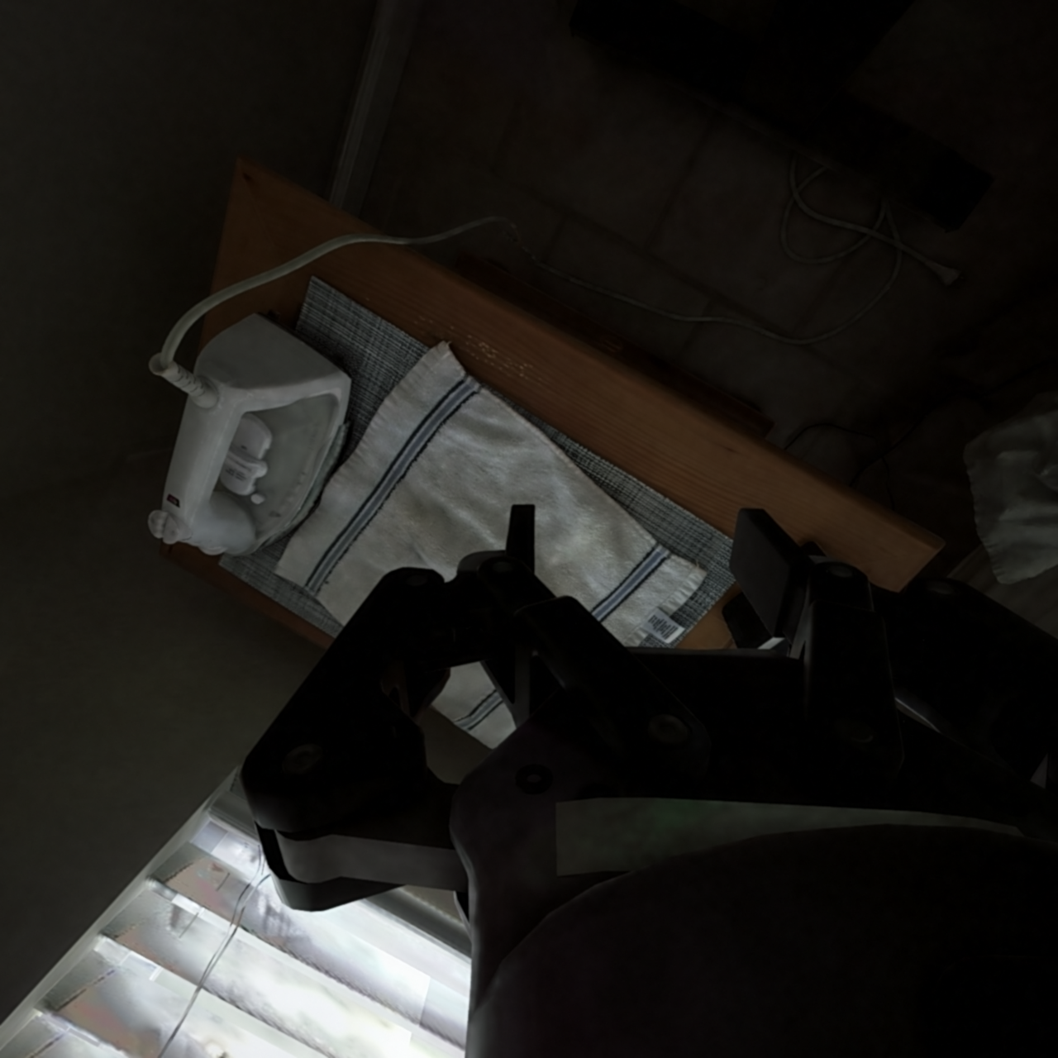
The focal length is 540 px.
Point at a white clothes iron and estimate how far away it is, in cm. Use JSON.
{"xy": [269, 481], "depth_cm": 47.7}
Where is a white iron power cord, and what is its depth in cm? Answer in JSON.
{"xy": [183, 326], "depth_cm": 31.9}
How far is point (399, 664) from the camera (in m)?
0.10
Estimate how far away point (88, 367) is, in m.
0.72
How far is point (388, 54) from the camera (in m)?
0.89
